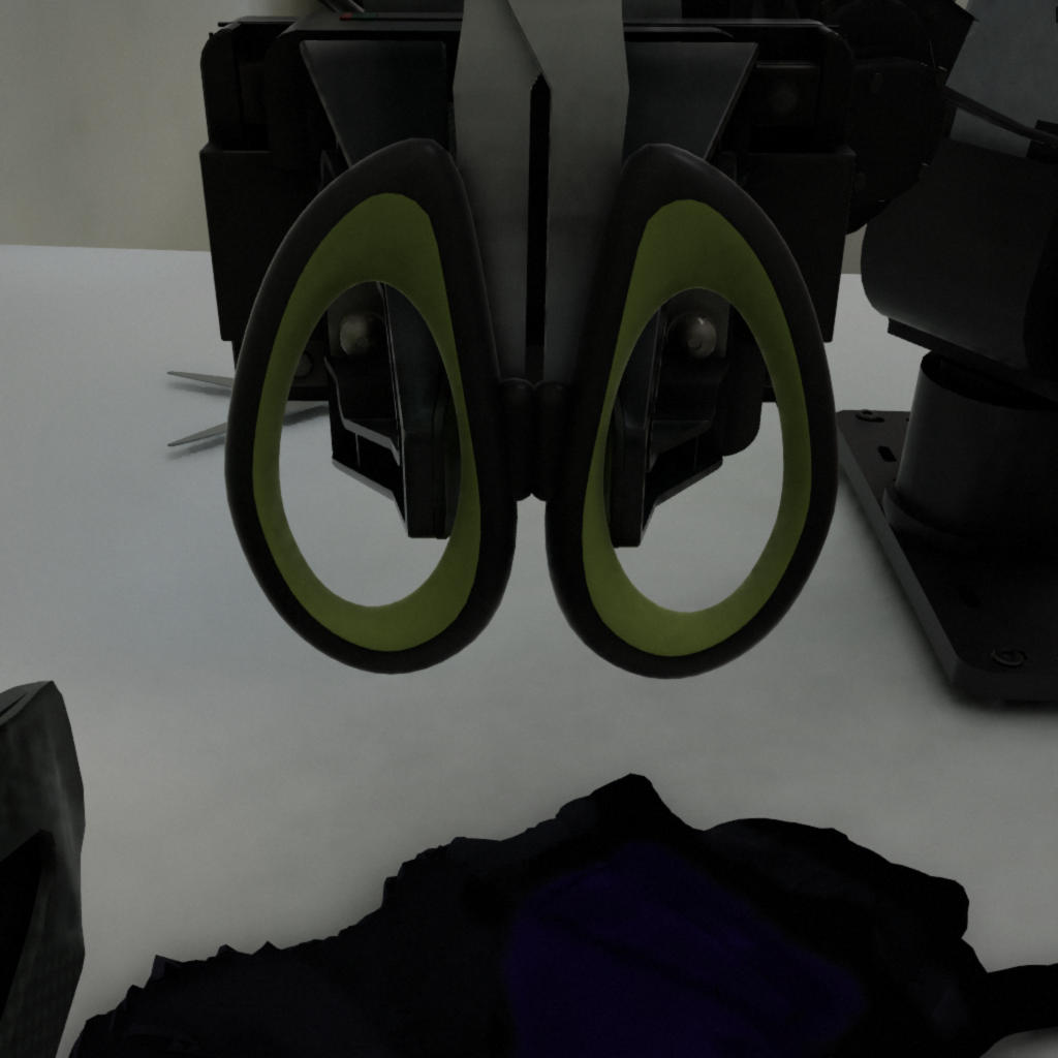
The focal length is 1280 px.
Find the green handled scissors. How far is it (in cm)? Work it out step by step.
Position in the image: (605, 218)
Edges: (244, 332), (823, 343)
Span in pixels = √((823 - 244)² + (343 - 332)²) = 579 px
Real span ≈ 5.8 cm
Distance from the camera = focal length × real span / span in pixels = 1280 × 5.8 / 579 = 12.8 cm
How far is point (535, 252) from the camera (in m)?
0.205
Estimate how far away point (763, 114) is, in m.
0.203
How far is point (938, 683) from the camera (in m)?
0.414
